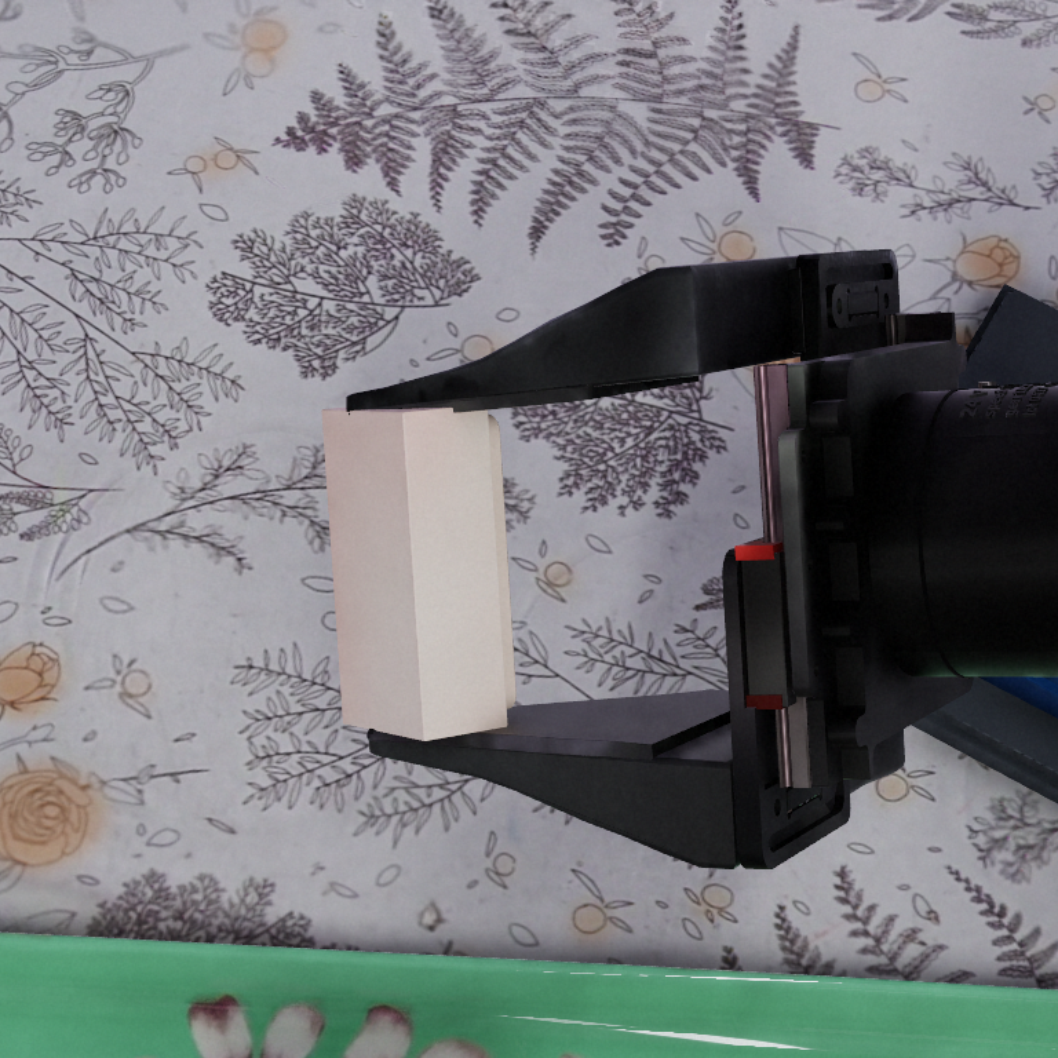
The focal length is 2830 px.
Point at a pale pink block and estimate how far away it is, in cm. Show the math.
Position in the image: (449, 553)
Opposite edges: (410, 409), (432, 739)
Size in pixels = √((432 - 410)² + (739 - 409)²) = 331 px
True size ≈ 6.4 cm
Distance = focal length · true size / size in pixels = 2830 · 6.4 / 331 = 54.7 cm
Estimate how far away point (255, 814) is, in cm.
74.5
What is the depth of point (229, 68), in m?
0.835
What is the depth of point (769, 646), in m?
0.528
